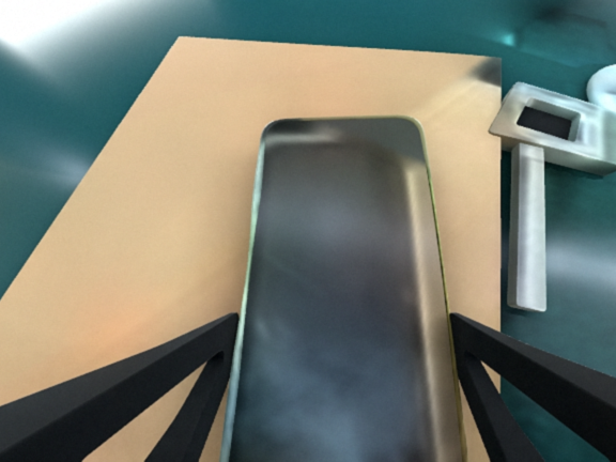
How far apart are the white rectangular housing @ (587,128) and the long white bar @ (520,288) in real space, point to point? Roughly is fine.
12cm
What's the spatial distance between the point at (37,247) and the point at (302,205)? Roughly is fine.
16cm
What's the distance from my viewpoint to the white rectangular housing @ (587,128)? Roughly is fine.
13cm
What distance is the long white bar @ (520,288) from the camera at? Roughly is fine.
11cm
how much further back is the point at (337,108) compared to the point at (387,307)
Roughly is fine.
7cm
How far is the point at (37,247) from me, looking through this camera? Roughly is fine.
17cm
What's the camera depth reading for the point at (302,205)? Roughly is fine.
11cm
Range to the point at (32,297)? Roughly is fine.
16cm
